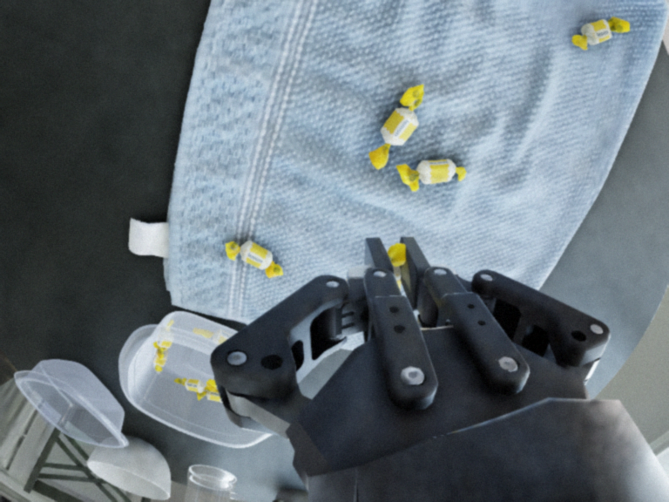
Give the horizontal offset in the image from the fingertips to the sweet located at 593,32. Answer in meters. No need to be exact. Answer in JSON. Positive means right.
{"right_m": 0.16}
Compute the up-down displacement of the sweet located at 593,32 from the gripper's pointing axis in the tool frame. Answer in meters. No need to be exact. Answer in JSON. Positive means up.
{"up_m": 0.15}
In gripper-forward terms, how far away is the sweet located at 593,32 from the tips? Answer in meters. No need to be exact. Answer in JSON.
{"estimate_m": 0.05}
